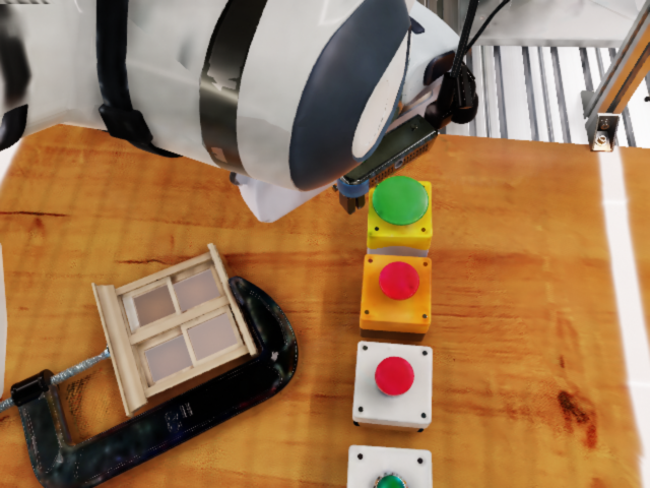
- How far does the point at column 577, row 318 lie from the point of view of this shot in cm? No need to be exact. Format: JSON
- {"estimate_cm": 57}
- The point at column 168, row 133 vs the wooden window at column 181, row 325, which is nearer the lens? Format: JSON
- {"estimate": "point at column 168, row 133"}
- The orange box at column 396, row 305 — depth in cm? No need to be exact. Format: JSON
- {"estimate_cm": 52}
- Depth-wise, the point at column 410, row 181 or the point at column 23, row 15: which comes first? Format: JSON
- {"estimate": "point at column 23, row 15"}
- Quick check: how far is the point at column 113, row 464 from the wooden window at column 181, row 325 in cm? No need to be exact. Format: JSON
- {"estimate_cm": 15}
- Estimate the distance from the camera to the point at column 191, row 144. Measure in cm. No need to be exact. Format: JSON
- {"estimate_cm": 25}
